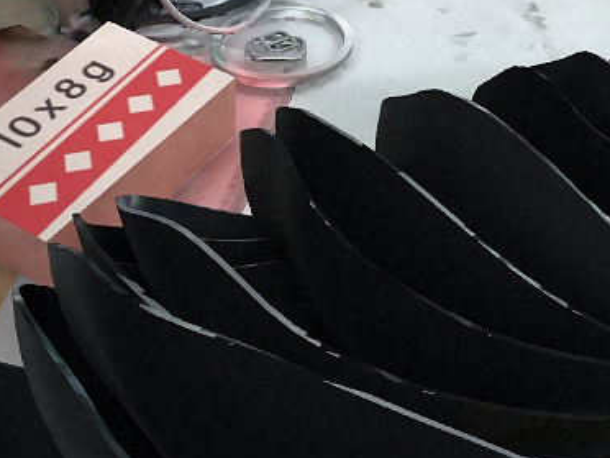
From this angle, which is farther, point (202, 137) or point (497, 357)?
point (202, 137)

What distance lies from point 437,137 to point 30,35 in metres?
0.327

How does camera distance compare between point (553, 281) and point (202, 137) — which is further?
point (202, 137)

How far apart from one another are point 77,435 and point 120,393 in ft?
0.124

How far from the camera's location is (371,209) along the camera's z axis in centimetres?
29.7

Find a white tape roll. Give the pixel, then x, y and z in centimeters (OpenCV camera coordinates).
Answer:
(241, 74), at (-3.7, -9.1, 52.6)

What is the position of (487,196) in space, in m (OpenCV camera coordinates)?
(0.061, -0.011, 0.295)

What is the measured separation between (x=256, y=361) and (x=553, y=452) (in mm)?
118

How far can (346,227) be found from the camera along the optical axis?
31.2cm

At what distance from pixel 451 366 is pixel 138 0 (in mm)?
370

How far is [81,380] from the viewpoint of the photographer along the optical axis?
31.8 cm

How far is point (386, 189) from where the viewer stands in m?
0.288

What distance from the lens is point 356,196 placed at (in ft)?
0.985

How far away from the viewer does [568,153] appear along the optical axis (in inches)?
11.83

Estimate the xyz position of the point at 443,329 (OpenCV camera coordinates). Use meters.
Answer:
(0.042, 0.030, 0.269)

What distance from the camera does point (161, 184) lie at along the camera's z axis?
459mm

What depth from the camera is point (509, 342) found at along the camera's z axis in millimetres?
268
